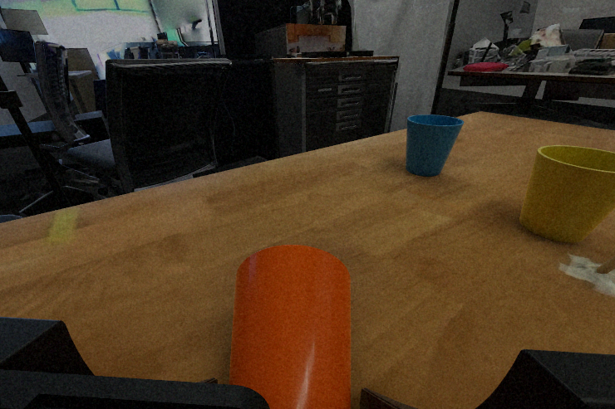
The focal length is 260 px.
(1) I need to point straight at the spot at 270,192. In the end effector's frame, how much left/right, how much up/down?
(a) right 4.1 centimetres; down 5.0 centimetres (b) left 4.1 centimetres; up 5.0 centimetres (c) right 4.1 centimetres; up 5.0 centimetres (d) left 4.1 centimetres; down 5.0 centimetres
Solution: b
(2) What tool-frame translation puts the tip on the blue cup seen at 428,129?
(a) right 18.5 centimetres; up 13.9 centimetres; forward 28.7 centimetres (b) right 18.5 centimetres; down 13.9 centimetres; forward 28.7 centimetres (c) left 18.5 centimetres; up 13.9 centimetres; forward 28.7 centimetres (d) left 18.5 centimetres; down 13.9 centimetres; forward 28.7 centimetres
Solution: a
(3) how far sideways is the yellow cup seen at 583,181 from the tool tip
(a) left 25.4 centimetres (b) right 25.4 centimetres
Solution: b
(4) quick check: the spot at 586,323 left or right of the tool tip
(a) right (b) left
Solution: a
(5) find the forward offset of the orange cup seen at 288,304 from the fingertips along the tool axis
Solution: 0.6 centimetres
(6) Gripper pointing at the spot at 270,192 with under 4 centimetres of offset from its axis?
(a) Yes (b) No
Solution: b
